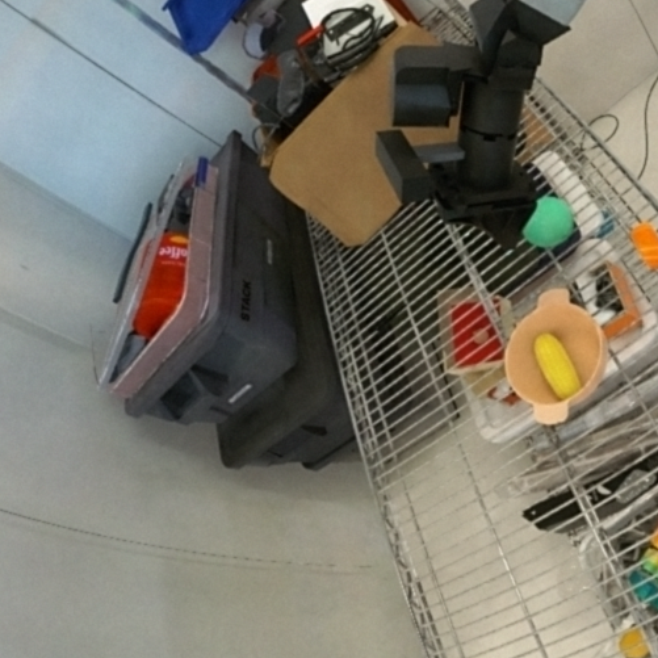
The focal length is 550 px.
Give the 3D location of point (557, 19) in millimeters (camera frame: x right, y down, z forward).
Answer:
(162, -231, 334)

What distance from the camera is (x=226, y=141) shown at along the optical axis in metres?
1.367

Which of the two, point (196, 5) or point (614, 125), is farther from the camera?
point (614, 125)

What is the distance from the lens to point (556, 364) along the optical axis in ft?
1.860

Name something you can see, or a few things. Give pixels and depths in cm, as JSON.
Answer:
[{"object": "blue plastic bin", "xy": [213, 9], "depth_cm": 95.7}]

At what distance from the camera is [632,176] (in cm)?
59.5

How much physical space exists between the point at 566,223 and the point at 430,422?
3.122 feet

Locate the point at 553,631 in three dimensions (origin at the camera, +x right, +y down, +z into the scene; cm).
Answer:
(49.8, 76.9, 113.7)

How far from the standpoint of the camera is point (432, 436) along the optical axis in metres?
1.619

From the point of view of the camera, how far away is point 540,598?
1.195 meters

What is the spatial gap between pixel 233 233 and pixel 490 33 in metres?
0.836

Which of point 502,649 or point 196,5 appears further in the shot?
point 502,649

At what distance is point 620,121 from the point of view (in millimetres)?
1441

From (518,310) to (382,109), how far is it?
1.900ft

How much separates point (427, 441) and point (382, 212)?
91.1 cm

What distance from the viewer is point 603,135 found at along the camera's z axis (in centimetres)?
147.7

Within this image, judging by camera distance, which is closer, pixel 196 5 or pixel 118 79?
pixel 196 5

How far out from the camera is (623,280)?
0.959m
